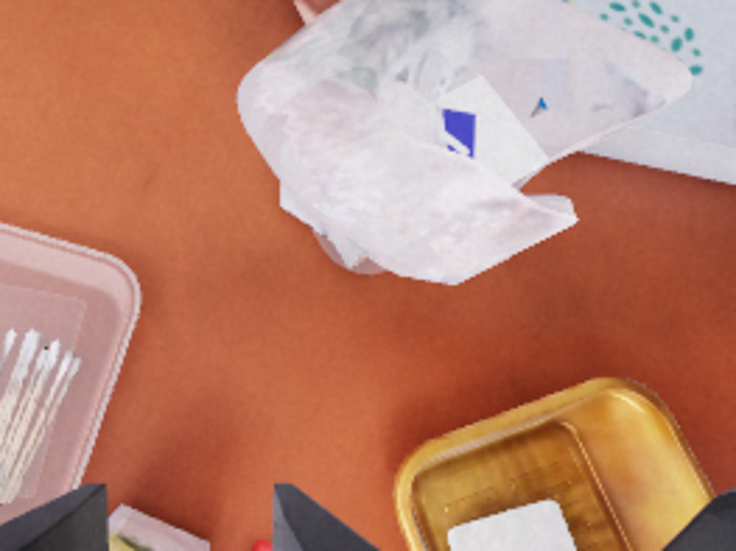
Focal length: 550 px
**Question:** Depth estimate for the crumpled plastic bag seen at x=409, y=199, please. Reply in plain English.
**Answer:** The range from the camera to the crumpled plastic bag seen at x=409, y=199 is 24.4 cm.

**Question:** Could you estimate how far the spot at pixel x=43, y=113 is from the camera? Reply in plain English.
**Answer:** The range from the camera to the spot at pixel x=43, y=113 is 29.9 cm.

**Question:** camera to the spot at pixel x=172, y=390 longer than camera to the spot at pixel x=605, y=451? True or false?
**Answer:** False

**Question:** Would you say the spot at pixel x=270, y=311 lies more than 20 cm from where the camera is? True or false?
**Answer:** True

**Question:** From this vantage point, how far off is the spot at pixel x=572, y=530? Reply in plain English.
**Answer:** The estimated depth of the spot at pixel x=572, y=530 from the camera is 33.0 cm.

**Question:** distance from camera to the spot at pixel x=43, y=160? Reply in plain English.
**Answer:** The z-distance from the camera to the spot at pixel x=43, y=160 is 29.3 cm.

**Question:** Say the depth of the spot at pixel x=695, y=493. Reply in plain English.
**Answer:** The distance from the camera to the spot at pixel x=695, y=493 is 30.3 cm.

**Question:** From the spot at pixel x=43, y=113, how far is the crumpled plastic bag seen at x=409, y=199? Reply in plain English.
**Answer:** Measured point to point, the spot at pixel x=43, y=113 and the crumpled plastic bag seen at x=409, y=199 are 23.2 cm apart.

